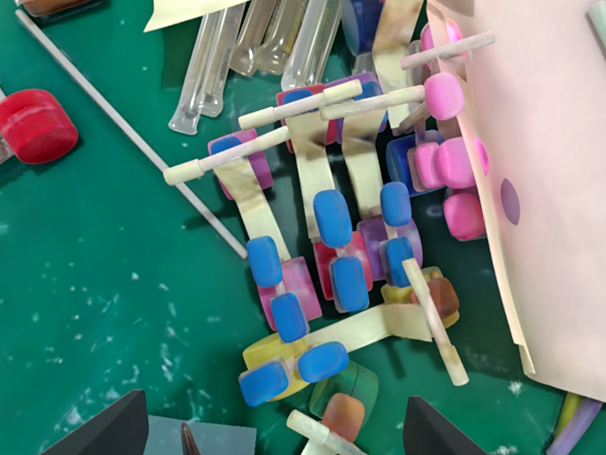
Checking the toy scooter at pixel x=280, y=300 against the surface at x=163, y=109, the farther from the camera turns out to be the surface at x=163, y=109.
The estimated depth of the long stick at pixel x=100, y=99 from the camera is 0.233 metres.
Measured from the camera, the farther of the translucent sticks at pixel x=208, y=95 and the surface at x=452, y=169 is the translucent sticks at pixel x=208, y=95.
The z-distance from the camera to the surface at x=483, y=308 is 0.231 metres.
The blue hot glue gun at pixel x=193, y=454 is at a depth of 0.203 metres.
The surface at x=511, y=419 appears at a camera distance of 0.226 metres.
